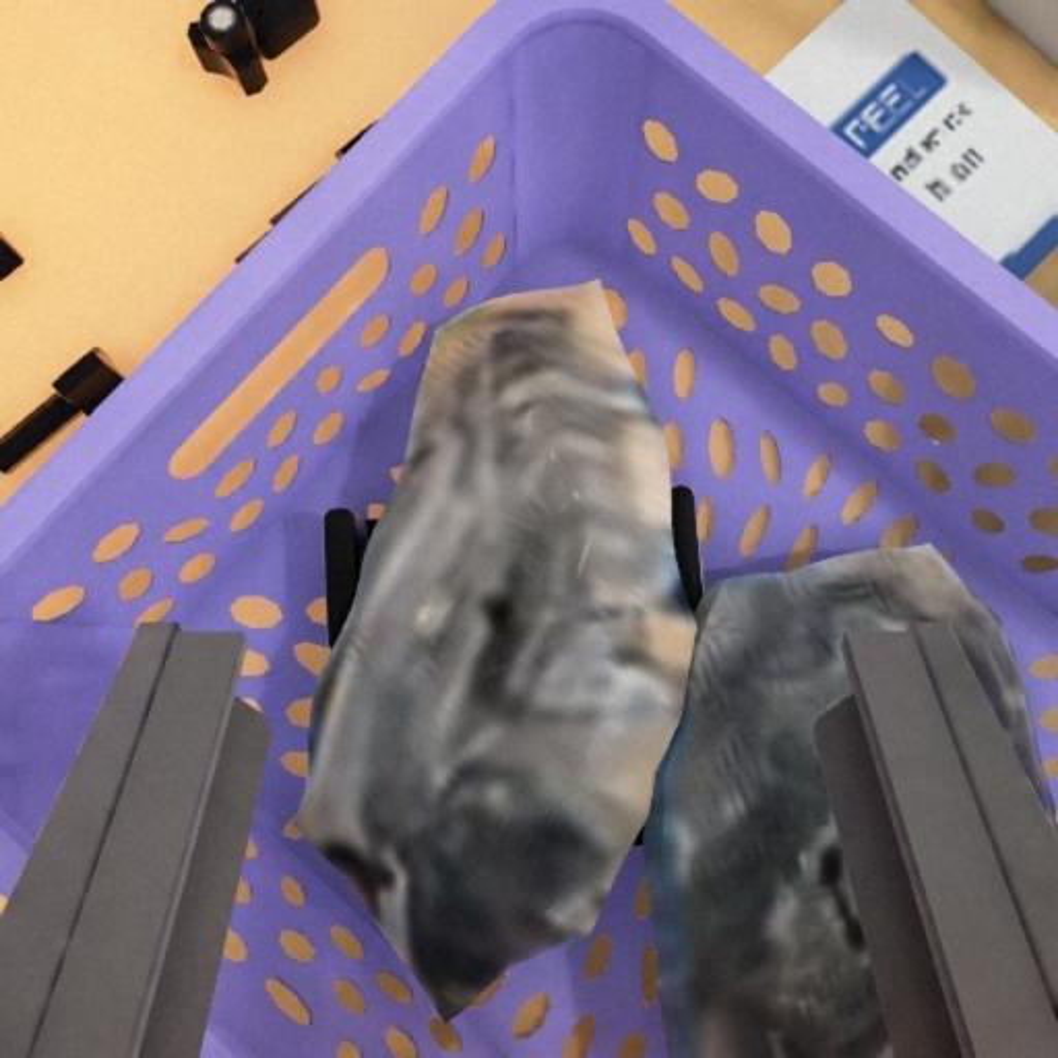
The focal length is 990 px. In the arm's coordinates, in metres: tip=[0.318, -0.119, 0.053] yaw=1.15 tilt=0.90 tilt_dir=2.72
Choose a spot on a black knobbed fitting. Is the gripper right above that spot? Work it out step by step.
Black knobbed fitting: at (228, 52)
Going straight down, the gripper lands at: (537, 638)
Offset right in the image ≈ -0.071 m
Offset up in the image ≈ 0.136 m
Image right, in the arm's axes = (cos(yaw), sin(yaw)) = (cos(1.15), sin(1.15)) = (0.408, 0.913)
Image up, in the arm's axes = (-sin(yaw), cos(yaw)) = (-0.913, 0.408)
Move = offset right × image right + offset up × image up = -0.071 × (0.408, 0.913) + 0.136 × (-0.913, 0.408) = (-0.153, -0.009) m
Target = tip + move = (0.318, -0.119) + (-0.153, -0.009) = (0.165, -0.128) m
Length of the move = √((-0.153)² + (-0.009)²) = 0.153 m
Lined up (within 0.02 m)? 0.153 ≥ 0.02, so no
